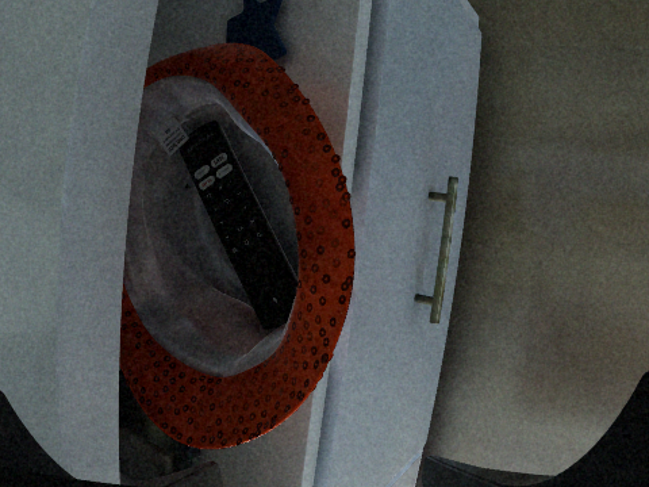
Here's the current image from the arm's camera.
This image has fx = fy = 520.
Say how the jaws should travel, in their own frame, to arrive at the black remote control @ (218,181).
Left by 6.8 cm; up by 1.2 cm; forward by 24.3 cm.

Which way is pixel (118,315) from the gripper, left or right?
Left.

To line the tool tip up with pixel (118,315), do you move up or down in the image?
Up.

In the approach direction, what's the distance between the fingertips and pixel (118,315)?
6.5 cm.

